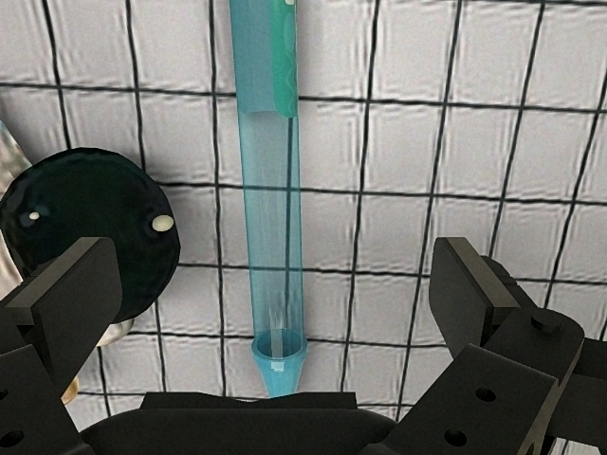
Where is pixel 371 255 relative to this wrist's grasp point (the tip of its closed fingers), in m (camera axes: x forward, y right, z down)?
(0.134, 0.046, 0.007)

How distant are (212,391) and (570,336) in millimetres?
264

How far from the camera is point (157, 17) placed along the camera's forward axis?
0.22 m

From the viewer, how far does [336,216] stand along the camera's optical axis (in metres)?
0.26

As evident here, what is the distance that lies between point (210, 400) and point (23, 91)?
0.23 m

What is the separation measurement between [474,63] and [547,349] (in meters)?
0.19

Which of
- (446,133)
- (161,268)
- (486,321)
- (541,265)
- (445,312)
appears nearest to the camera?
(486,321)

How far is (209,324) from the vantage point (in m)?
0.29

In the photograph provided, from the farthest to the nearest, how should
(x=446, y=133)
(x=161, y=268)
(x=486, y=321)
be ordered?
(x=446, y=133), (x=161, y=268), (x=486, y=321)

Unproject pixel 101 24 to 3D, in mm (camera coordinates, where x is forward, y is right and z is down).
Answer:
(223, -96, -97)

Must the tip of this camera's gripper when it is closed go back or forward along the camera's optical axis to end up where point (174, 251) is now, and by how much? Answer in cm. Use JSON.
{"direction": "forward", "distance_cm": 9.2}

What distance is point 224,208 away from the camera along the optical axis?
0.847ft

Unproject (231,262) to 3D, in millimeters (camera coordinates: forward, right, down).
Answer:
(270, -41, 20)

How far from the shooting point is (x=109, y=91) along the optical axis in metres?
0.23

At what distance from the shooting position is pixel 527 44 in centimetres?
22.5

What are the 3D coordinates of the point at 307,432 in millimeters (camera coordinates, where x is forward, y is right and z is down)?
(61, 1, 27)

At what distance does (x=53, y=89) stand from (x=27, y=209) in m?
0.07

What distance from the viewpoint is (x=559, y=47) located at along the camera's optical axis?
226 millimetres

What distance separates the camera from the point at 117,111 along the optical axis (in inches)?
9.40

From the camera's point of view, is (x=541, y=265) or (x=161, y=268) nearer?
(x=161, y=268)

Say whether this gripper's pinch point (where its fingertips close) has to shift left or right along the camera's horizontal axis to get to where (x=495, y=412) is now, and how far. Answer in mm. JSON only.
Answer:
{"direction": "right", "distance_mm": 31}

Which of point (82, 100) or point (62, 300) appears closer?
point (62, 300)

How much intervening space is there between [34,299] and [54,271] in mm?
12

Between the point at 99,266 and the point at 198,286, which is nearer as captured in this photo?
the point at 99,266

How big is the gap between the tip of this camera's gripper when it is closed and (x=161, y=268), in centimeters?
10.3

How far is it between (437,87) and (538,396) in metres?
0.20

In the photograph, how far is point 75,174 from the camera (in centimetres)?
19.8
